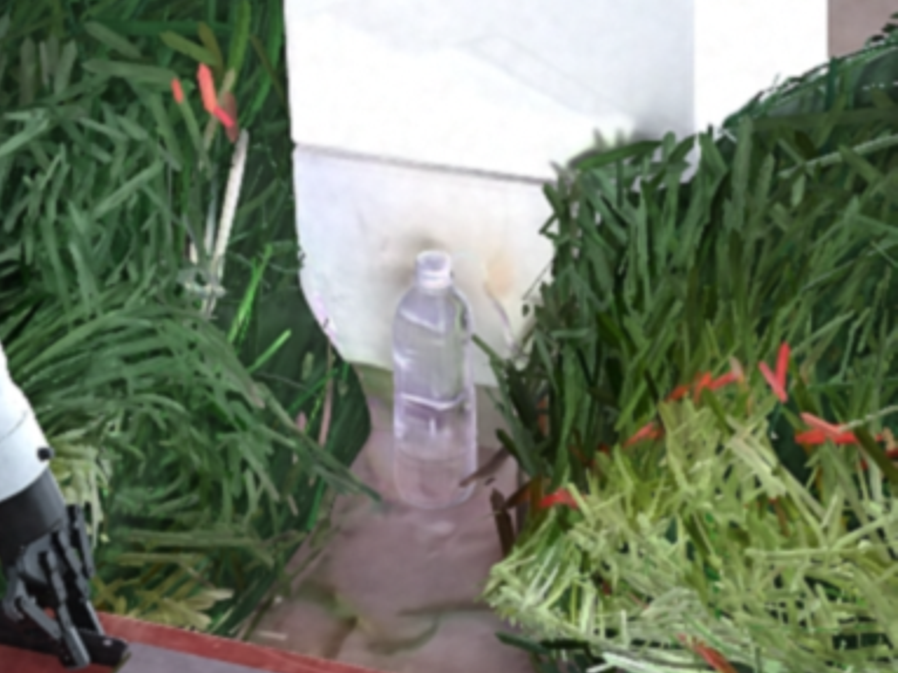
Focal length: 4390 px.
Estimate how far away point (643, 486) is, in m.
3.539
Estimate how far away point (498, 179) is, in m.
3.840
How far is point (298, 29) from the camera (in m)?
3.825
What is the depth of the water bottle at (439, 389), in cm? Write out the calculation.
Real size ≈ 7.0 cm
Endpoints: (394, 391), (473, 389)
Apparent size = √((473 − 394)² + (391 − 389)²) = 79 px
Depth = focal length × real size / apparent size = 4390 × 7.0 / 79 = 389.0 cm
